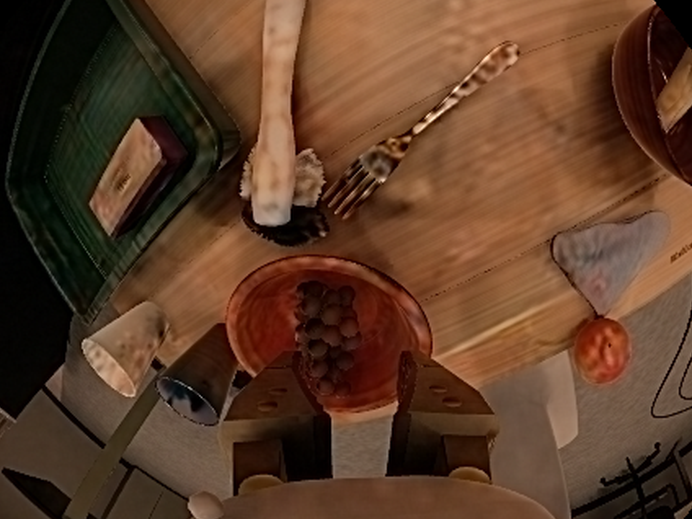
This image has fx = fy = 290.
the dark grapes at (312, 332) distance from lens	20.3 cm
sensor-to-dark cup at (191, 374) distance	22.2 cm
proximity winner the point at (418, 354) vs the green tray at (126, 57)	The point at (418, 354)
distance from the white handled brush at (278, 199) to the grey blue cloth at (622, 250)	31.2 cm
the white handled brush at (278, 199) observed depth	19.3 cm
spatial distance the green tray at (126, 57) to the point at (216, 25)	10.9 cm
